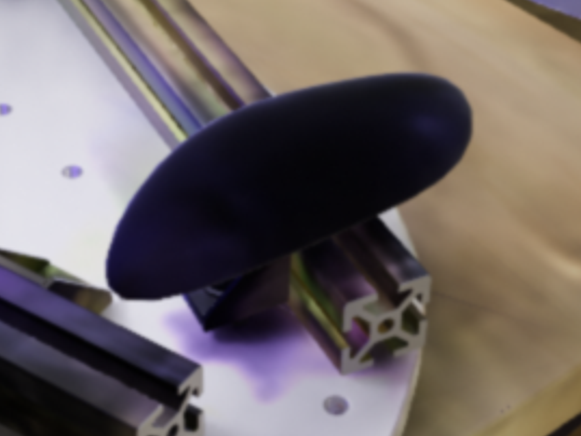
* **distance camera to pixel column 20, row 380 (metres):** 0.37
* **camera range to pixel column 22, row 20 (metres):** 0.53
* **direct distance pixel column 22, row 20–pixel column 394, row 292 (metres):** 0.20
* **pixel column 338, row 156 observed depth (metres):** 0.39
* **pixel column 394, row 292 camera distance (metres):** 0.40
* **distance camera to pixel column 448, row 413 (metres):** 0.40
